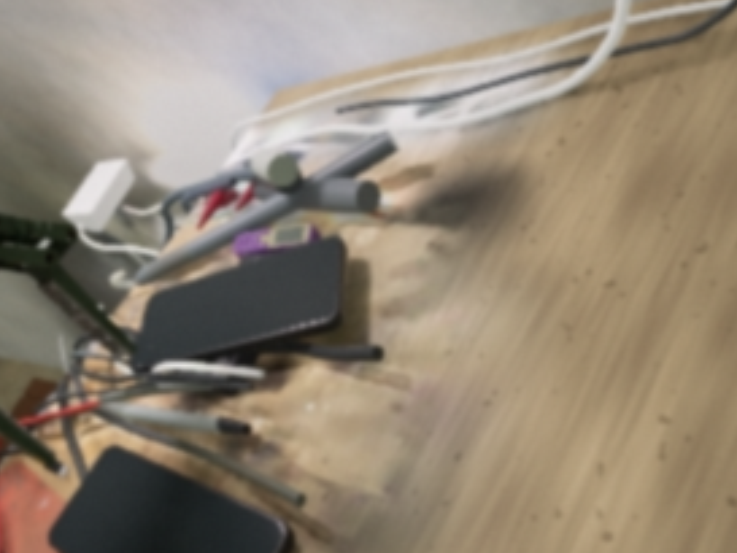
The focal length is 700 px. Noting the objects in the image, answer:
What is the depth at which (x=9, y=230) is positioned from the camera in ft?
1.130

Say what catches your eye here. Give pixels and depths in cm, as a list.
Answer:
- black smartphone [303,300]: 44.5 cm

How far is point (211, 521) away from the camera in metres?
0.376

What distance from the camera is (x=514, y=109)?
0.520 m

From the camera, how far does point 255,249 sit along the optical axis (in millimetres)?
519
